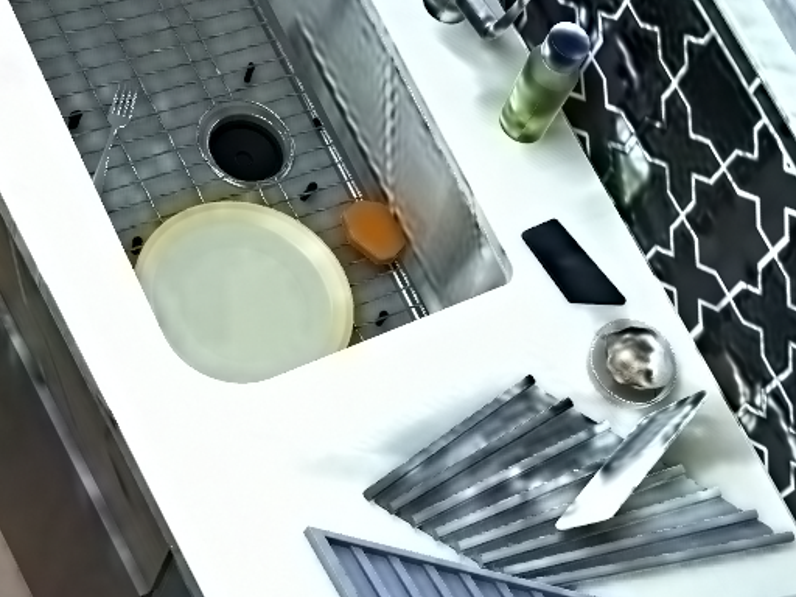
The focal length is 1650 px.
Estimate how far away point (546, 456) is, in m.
1.800
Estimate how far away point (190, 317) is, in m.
1.951
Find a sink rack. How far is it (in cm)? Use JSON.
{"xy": [310, 192], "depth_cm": 207.2}
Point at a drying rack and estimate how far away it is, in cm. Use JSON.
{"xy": [591, 504], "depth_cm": 175.4}
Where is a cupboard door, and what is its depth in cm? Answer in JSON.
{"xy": [44, 501], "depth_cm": 210.6}
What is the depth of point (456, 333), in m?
1.830
